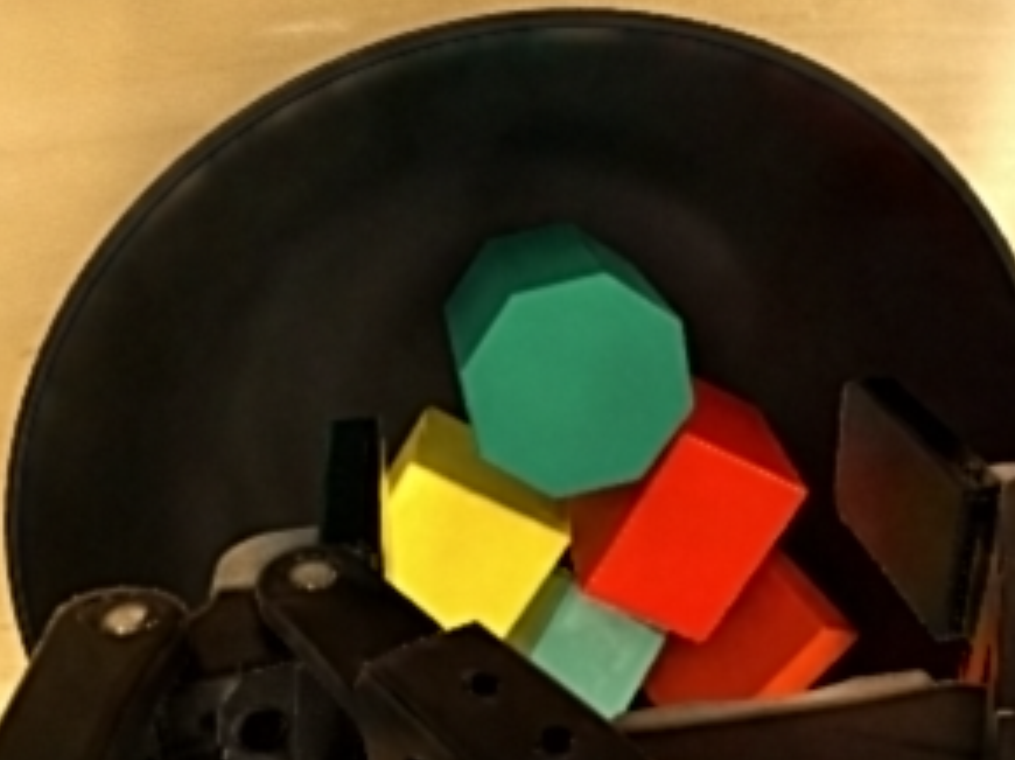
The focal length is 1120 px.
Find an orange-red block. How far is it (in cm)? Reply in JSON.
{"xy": [659, 520], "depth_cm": 19.1}
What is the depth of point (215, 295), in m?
0.192
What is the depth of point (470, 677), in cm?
8.7
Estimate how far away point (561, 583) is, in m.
0.208
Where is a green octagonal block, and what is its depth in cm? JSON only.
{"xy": [586, 344], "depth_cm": 17.8}
